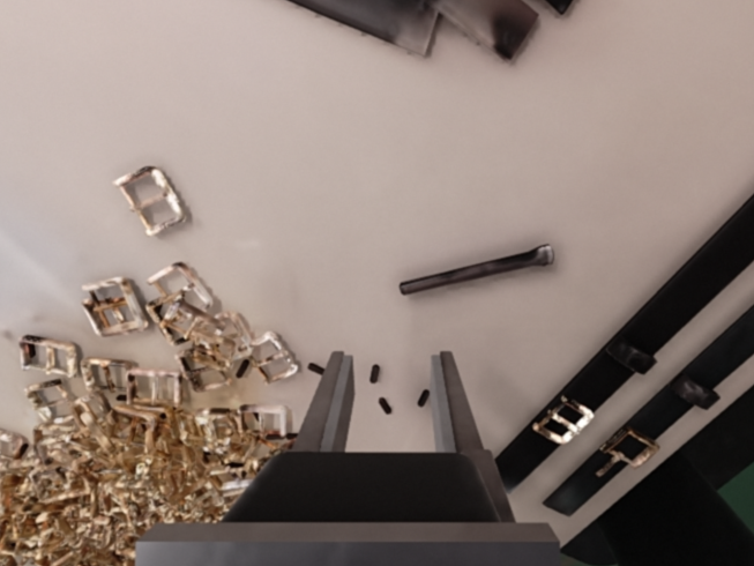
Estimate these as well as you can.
Gripper needs to face the black strap seen at <656, 314>. What's the shift across and up/down? No need to be exact. Write numbers in words.
five inches right / zero inches up
Which direction, left or right, aligns the end effector with the buckle seen at <169, 193>?
left
Need to align with the spot at pixel <22, 538>: what's my horizontal and vertical correction? No need to be exact. Write numbers in words.
eight inches left / five inches down
Tell me the distance from the viewpoint to the black strap seen at <656, 314>. No need to be exact. Write numbers in words.
seven inches
Along the approach vector, what's the offset from the TCP to the spot at pixel <22, 538>? No need to be exact. Write numbers in words.
one inch
Tell me whether the hand should shift up or down, as the wrist camera sees it, to point at the buckle seen at <169, 193>.
up
Am I, at my fingertips, closer than 3 inches to the spot at pixel <128, 366>? Return a boolean.
false
Depth estimate for the buckle seen at <169, 193>, please. No need to be exact. Write numbers in words.
six inches
